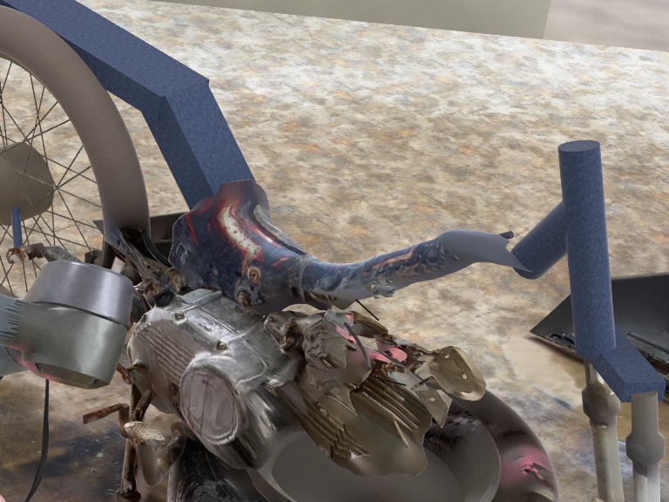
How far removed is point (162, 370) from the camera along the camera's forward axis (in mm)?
1981

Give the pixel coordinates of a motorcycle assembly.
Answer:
(216, 362)

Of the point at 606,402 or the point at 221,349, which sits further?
the point at 221,349

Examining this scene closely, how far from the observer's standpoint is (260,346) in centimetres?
192.5

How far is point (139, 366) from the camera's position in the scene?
199.2 cm

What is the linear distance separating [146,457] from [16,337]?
0.57m

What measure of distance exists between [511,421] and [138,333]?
1.906 ft

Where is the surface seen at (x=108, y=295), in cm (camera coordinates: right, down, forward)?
(-21.3, 4.2, 135.9)

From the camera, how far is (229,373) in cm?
186.8

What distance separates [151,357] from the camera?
78.28 inches

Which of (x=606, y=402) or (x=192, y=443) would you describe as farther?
(x=192, y=443)

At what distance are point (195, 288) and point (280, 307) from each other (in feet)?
0.45

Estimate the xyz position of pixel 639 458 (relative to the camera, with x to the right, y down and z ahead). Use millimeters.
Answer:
(345, 235, 1626)

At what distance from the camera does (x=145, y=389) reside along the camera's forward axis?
2.02 m

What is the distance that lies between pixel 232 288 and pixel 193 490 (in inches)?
11.00

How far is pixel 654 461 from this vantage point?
1.63m

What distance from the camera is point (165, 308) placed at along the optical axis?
1960 millimetres

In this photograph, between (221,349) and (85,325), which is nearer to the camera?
(85,325)
